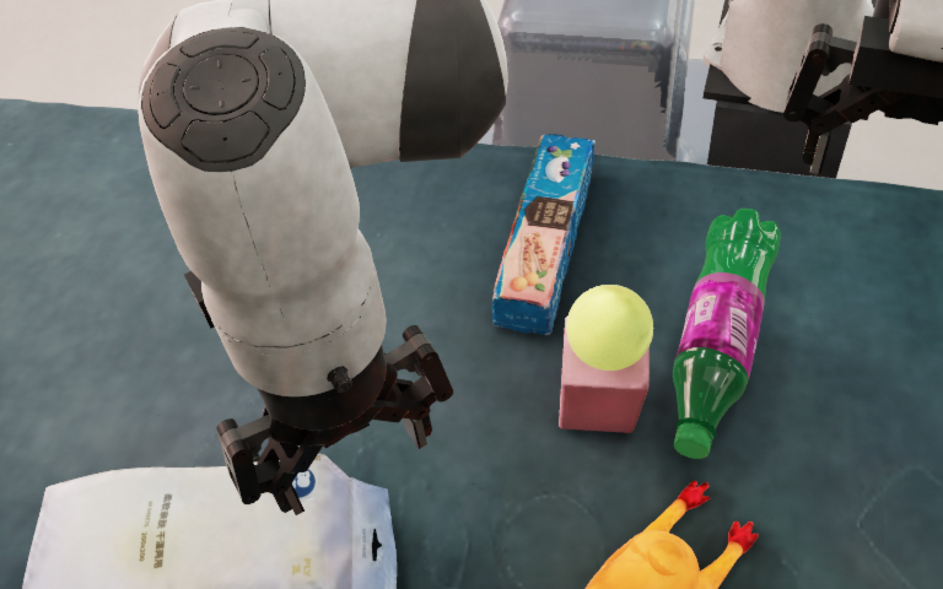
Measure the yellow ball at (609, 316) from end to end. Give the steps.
Actual span: about 6.6 cm
Edges: (609, 284), (609, 370)
Apparent span = 370 - 284 = 86 px
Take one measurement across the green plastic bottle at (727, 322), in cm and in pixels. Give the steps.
Actual span: about 6.1 cm
Edges: (687, 312), (759, 330)
Apparent span = sqrt((759 - 687)^2 + (330 - 312)^2) = 74 px
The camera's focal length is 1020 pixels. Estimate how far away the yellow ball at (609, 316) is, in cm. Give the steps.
Distance = focal length * actual span / apparent span = 1020 * 6.6 / 86 = 78.3 cm
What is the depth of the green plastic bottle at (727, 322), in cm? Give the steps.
Distance = focal length * actual span / apparent span = 1020 * 6.1 / 74 = 84.1 cm
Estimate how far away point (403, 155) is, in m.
0.527
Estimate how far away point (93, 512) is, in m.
0.768
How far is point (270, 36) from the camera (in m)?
0.437
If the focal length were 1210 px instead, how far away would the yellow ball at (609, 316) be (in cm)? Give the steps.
Distance = focal length * actual span / apparent span = 1210 * 6.6 / 86 = 92.9 cm
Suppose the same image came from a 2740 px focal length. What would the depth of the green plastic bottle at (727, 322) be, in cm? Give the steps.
Distance = focal length * actual span / apparent span = 2740 * 6.1 / 74 = 225.9 cm
